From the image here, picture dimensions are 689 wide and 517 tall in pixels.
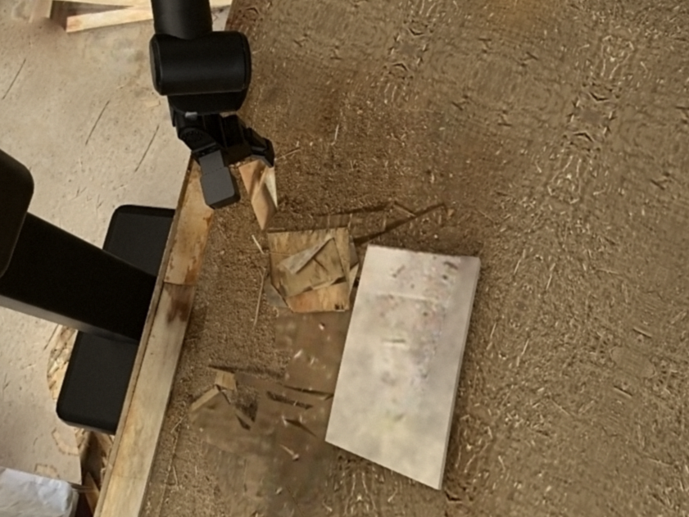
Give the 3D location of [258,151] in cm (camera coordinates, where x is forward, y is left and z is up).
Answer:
(112.8, 13.7, 16.9)

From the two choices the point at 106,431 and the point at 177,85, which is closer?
the point at 177,85

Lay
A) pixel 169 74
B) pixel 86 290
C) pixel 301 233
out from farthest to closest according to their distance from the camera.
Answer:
pixel 86 290, pixel 301 233, pixel 169 74

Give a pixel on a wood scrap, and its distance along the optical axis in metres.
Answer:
(266,205), 1.224 metres

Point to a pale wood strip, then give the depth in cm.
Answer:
(151, 415), 117.3 cm

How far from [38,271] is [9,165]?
0.37m

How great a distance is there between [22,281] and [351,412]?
615mm

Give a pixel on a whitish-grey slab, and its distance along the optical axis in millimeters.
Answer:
(402, 432), 1031 millimeters

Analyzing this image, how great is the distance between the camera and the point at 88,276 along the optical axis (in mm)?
1390

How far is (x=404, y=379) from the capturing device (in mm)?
1051

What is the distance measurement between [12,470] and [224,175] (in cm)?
117.7

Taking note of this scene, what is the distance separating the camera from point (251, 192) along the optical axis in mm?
1239

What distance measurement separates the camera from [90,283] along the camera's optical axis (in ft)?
4.59

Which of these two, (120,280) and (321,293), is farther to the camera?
(120,280)

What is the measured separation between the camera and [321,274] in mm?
1153

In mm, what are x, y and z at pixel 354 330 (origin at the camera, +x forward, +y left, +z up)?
(1092, -15, -109)

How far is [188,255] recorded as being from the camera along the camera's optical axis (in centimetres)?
123.9

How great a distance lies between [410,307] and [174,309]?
41.0cm

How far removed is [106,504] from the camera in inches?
45.35

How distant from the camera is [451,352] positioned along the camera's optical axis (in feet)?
3.42
